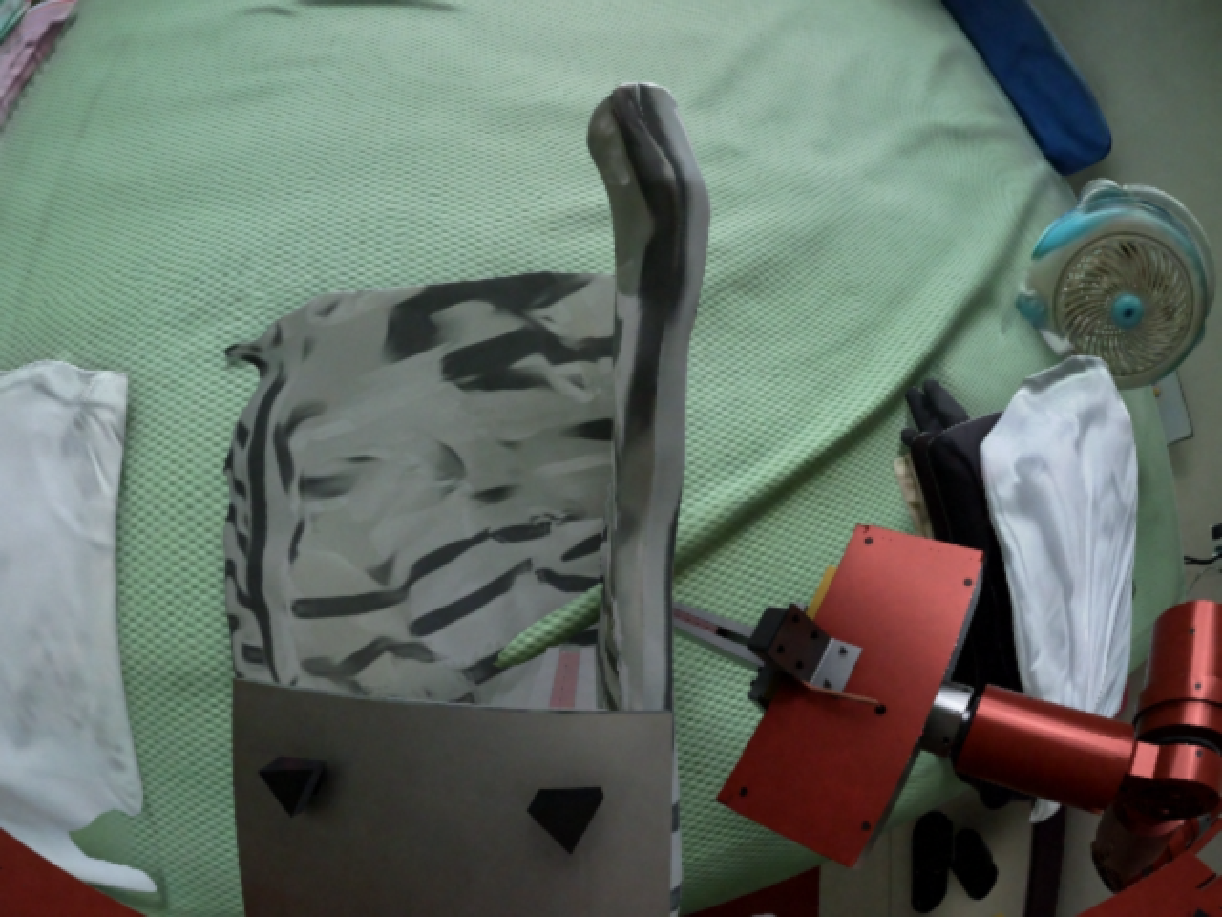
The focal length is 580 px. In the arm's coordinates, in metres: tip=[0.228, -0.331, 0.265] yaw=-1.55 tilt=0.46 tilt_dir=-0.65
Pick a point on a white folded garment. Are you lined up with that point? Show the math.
White folded garment: pixel (1068, 585)
Spot straight below the gripper: (494, 641)
Error right in the image ≈ 0.382 m
Error up in the image ≈ 0.013 m
Image right, in the arm's axes = (cos(yaw), sin(yaw)) = (cos(-1.55), sin(-1.55)) = (0.021, -1.000)
Image up, in the arm's axes = (-sin(yaw), cos(yaw)) = (1.000, 0.021)
Move = error right · image right + error up · image up = 0.382 · (0.021, -1.000) + 0.013 · (1.000, 0.021) = (0.021, -0.382) m
New position = tip + move = (0.228, -0.331) + (0.021, -0.382) = (0.249, -0.713) m
Length of the move = √(0.021² + (-0.382)²) = 0.383 m
Lined up (within 0.02 m)? 0.383 ≥ 0.02, so no
